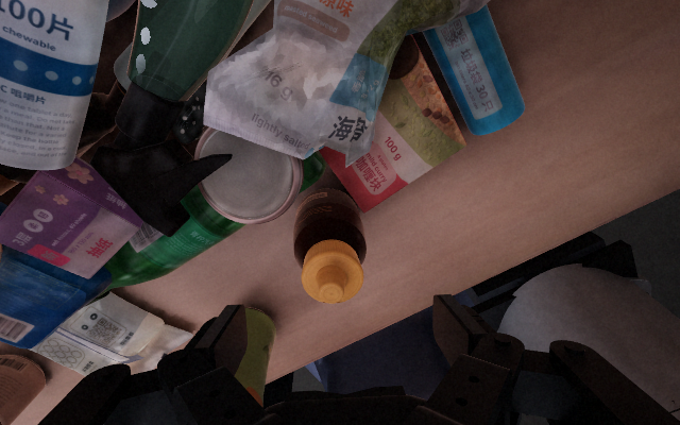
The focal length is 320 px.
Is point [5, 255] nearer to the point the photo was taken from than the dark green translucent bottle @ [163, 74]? No
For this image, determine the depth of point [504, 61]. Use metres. Approximately 0.217 metres
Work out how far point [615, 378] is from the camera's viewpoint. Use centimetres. Approximately 8.1 centimetres
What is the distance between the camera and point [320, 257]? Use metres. Approximately 0.198 metres
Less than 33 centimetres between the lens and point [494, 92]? Yes
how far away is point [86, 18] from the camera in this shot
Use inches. Approximately 5.8 inches
